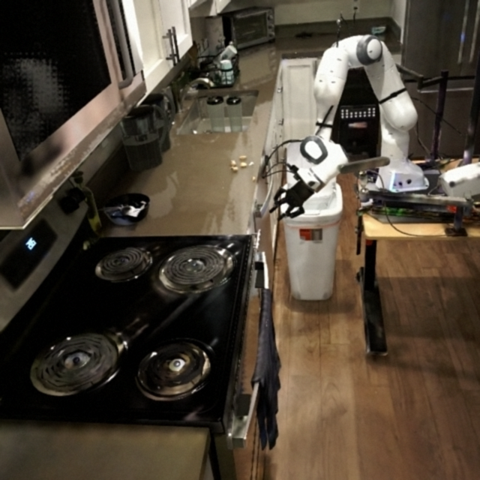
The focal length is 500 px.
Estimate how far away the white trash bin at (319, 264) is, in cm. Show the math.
Actual span ≈ 25.0 cm
Edges: (288, 263), (335, 261)
Apparent span = √((335 - 288)² + (263 - 261)²) = 47 px
Depth = focal length · actual span / apparent span = 500 · 25.0 / 47 = 266.0 cm
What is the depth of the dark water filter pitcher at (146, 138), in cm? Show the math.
Actual span ≈ 21.0 cm
Edges: (123, 145), (166, 132)
Apparent span = √((166 - 123)² + (145 - 132)²) = 45 px
Depth = focal length · actual span / apparent span = 500 · 21.0 / 45 = 233.3 cm
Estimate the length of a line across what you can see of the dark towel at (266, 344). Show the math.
Actual span ≈ 46.7 cm
Edges: (263, 450), (268, 288)
Apparent span = √((268 - 263)² + (450 - 288)²) = 162 px
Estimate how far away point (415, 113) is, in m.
1.927
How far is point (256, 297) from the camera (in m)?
1.760
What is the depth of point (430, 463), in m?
1.920
